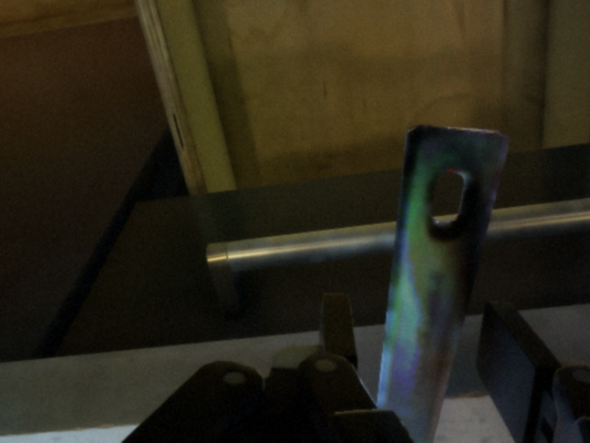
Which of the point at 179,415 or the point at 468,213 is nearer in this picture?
the point at 179,415

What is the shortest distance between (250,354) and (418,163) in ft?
0.331

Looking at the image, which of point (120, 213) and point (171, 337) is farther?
point (120, 213)

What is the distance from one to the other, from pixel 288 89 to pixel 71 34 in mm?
549

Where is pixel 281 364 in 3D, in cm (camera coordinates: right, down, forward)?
(-0.3, 3.1, 13.3)

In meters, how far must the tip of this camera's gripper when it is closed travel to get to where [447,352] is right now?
0.011

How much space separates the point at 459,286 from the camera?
6.14 inches

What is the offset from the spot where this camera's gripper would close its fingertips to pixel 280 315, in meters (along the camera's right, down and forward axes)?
(-0.039, 0.009, 0.084)

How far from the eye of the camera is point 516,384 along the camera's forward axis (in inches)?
5.56

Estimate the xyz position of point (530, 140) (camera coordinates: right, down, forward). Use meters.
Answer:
(0.180, -0.062, 0.464)

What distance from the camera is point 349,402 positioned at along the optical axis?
0.360 feet

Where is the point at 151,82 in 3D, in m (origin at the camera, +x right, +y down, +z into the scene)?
(-0.138, -0.133, 0.582)

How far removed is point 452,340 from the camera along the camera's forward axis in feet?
0.542

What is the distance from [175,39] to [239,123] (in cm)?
10.9

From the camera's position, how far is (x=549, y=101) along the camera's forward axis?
437mm

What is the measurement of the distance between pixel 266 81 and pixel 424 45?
4.58 inches

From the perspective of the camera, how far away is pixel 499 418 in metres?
0.182

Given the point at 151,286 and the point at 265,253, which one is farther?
the point at 151,286

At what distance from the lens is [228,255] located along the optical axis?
0.240 meters

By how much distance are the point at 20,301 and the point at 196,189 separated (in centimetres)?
14.2

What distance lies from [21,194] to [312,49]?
222 mm

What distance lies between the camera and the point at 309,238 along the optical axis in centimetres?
23.7

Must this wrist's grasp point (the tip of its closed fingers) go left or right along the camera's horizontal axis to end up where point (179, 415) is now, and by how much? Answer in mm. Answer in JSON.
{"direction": "left", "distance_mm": 52}

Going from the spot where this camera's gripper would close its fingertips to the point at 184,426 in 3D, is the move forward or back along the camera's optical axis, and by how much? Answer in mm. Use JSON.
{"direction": "back", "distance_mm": 69}

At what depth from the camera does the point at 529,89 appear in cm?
44.4

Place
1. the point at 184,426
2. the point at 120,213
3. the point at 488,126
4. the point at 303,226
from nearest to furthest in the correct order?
the point at 184,426 < the point at 303,226 < the point at 120,213 < the point at 488,126

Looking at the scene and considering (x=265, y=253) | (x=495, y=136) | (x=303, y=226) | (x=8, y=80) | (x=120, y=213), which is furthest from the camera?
(x=8, y=80)
